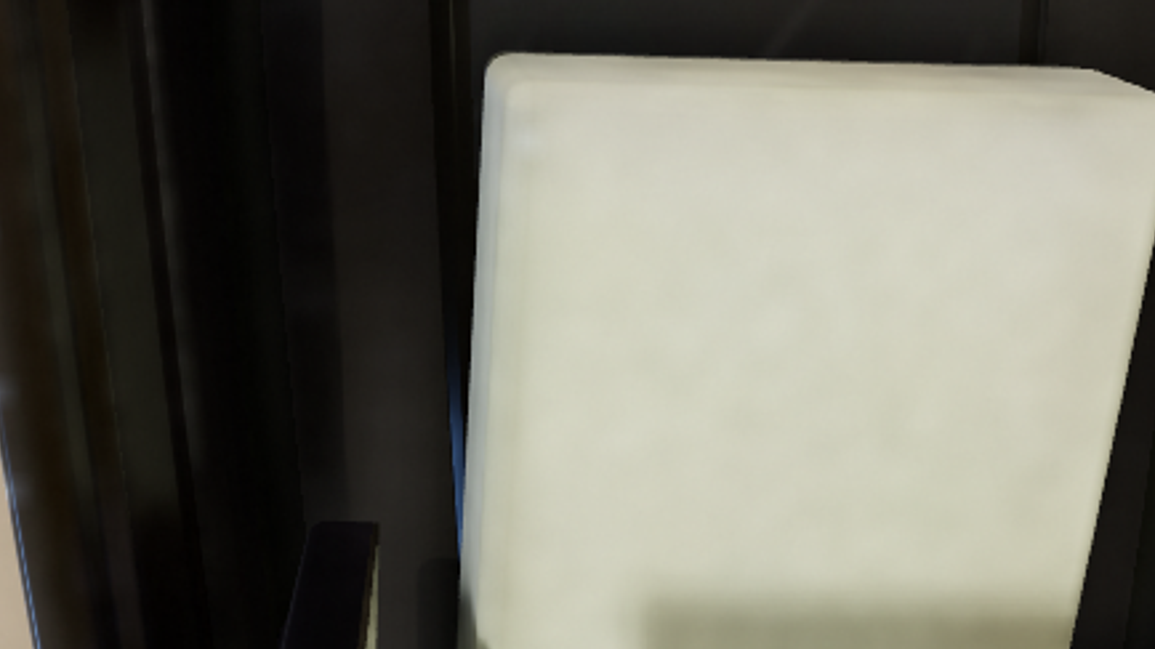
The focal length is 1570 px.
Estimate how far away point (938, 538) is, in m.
0.16
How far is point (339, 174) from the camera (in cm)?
16.8
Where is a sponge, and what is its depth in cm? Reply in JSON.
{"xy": [866, 559], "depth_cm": 16.4}
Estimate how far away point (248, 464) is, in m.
0.17
